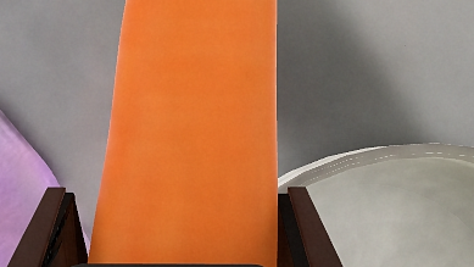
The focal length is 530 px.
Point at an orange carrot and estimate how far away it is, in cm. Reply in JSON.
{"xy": [201, 163], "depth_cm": 10.7}
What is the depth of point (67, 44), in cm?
23.4
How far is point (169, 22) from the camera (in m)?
0.110
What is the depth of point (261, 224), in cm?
11.2
